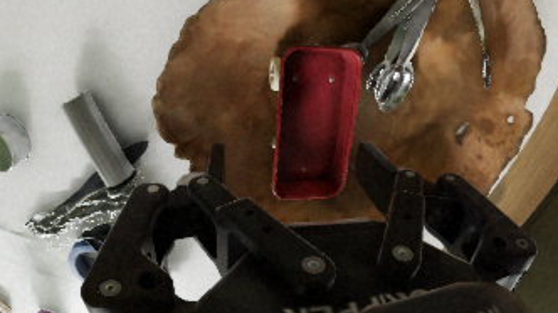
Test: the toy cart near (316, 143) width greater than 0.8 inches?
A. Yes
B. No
A
